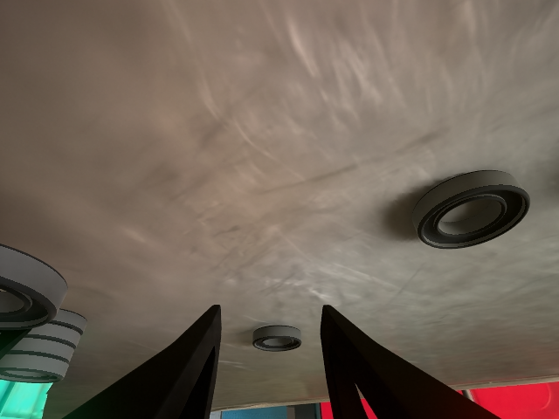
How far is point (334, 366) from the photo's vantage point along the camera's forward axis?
0.325 feet

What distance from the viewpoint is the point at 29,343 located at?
325 millimetres

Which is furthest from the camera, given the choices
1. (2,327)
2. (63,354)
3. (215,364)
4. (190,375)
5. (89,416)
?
(63,354)

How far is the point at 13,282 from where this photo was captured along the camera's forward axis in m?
0.133

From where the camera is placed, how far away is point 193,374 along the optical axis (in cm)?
7.3

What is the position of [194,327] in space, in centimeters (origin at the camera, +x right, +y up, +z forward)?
(-2.6, -3.6, 8.7)

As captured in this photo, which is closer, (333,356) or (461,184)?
(333,356)

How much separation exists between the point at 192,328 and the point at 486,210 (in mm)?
235

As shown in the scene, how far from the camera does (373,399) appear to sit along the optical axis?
0.066 metres

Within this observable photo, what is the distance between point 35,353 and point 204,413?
358 mm

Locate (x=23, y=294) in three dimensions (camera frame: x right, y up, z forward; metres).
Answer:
(-0.131, -0.043, 0.148)

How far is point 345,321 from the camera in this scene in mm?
95

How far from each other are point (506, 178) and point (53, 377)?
20.29 inches

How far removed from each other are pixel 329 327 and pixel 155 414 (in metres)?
0.064

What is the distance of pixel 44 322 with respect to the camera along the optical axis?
0.538 ft

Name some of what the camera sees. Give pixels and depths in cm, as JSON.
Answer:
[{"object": "dark grey ring", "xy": [494, 216], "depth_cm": 21.8}]

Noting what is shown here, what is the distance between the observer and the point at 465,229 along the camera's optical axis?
23.2cm

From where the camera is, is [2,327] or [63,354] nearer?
[2,327]
